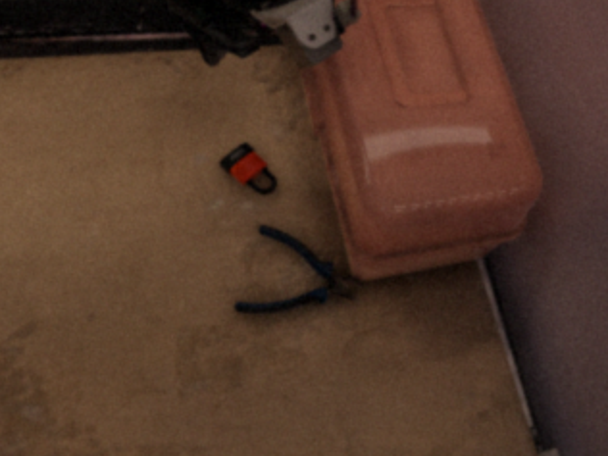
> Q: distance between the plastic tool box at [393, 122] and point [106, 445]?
46 centimeters
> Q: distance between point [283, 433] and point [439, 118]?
40 centimeters
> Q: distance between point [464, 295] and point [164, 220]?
40 centimeters
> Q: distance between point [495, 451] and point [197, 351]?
38 centimeters
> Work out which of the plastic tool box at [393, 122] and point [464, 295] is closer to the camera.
The plastic tool box at [393, 122]
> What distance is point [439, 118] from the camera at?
58 centimeters
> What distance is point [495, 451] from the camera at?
65 centimeters
